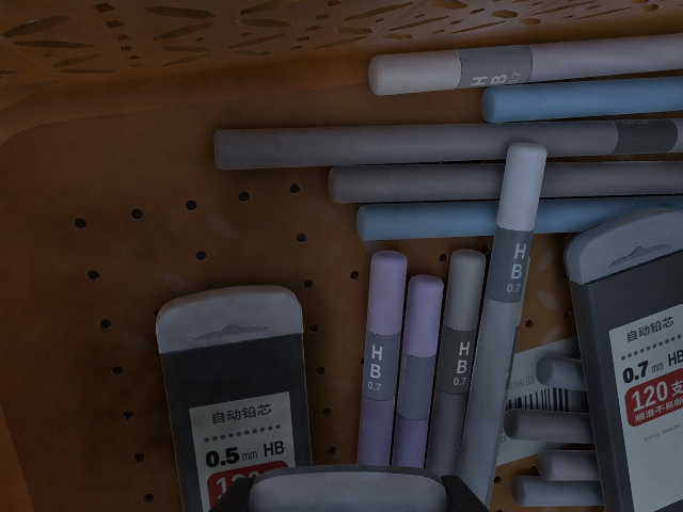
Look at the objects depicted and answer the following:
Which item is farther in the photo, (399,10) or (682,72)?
(682,72)

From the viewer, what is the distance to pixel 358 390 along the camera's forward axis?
0.159 meters

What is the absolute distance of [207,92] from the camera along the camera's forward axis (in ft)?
0.427

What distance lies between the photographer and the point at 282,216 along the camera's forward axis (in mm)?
142

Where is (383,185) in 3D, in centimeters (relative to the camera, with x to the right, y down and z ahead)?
(1.0, -1.6, 13.7)

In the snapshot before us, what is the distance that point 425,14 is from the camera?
10.1 centimetres

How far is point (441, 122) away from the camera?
146 mm

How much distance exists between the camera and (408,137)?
13.6cm

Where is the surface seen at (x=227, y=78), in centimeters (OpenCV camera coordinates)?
(-2.5, -3.8, 12.9)

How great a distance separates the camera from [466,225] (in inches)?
5.72

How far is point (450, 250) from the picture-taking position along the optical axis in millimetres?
155

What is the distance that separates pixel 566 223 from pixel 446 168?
3.6cm

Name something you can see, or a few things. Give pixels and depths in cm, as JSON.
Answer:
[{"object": "grey cylinder", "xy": [530, 163], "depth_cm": 13.6}, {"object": "blue cylinder", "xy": [514, 110], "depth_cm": 14.1}, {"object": "pale pink cylinder", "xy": [519, 70], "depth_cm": 13.9}]

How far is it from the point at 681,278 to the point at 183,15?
138mm

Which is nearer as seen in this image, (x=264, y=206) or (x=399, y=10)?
(x=399, y=10)

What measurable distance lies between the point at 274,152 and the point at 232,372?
0.052 meters

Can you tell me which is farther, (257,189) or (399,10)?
(257,189)

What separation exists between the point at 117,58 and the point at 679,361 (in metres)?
0.154
